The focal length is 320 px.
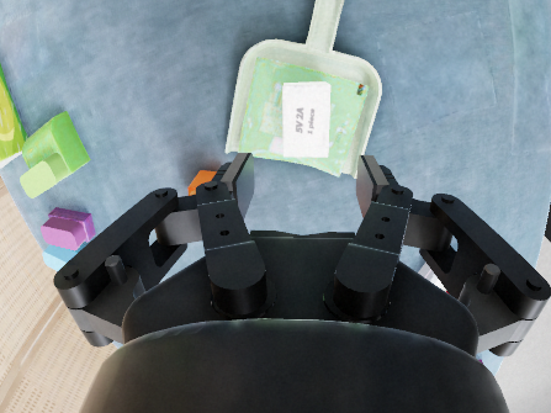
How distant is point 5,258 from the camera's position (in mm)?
801

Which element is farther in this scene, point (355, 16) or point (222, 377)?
point (355, 16)

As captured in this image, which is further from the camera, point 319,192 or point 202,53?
point 319,192

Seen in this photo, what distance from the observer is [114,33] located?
9.71 inches

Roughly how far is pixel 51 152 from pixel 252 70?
0.730ft

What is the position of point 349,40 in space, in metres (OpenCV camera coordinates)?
(0.059, -0.140, 0.236)

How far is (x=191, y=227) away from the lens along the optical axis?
11.6 centimetres

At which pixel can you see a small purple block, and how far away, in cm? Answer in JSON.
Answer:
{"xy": [59, 222], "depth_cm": 33.2}

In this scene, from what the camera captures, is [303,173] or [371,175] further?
[303,173]

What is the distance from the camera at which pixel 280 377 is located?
0.082 ft

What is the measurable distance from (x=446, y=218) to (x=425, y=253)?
0.067ft

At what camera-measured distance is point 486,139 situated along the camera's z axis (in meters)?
0.26

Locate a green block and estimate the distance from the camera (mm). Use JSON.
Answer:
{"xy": [58, 151], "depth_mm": 272}

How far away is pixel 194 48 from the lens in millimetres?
252

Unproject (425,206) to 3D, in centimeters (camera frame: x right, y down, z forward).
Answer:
(5.6, 0.0, 11.0)

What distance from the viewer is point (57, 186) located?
340 mm

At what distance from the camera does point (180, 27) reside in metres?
0.24

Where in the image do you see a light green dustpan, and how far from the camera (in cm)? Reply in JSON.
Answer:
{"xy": [329, 8], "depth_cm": 20.6}

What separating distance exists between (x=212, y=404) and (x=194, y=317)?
0.143 ft

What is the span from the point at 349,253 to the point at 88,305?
0.07 metres
